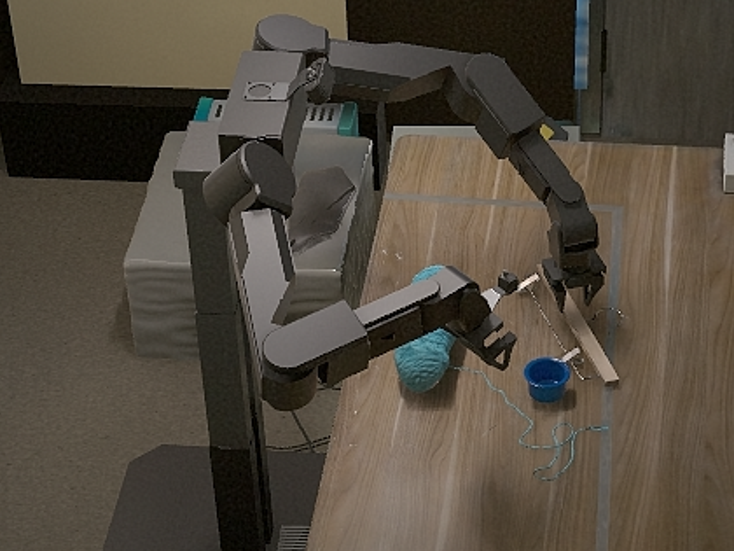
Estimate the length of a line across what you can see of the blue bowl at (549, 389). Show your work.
True size ≈ 8.7 cm
Opposite edges: (547, 356), (547, 404)
Size in the image = 404 - 356 = 48 px
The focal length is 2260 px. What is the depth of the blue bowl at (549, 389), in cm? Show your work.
Distance = focal length · true size / size in the image = 2260 · 8.7 / 48 = 409.6 cm
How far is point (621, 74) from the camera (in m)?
5.960
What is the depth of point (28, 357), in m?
5.544
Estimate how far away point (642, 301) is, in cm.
417.8
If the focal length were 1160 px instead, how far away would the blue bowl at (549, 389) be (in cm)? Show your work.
Distance = focal length · true size / size in the image = 1160 · 8.7 / 48 = 210.2 cm
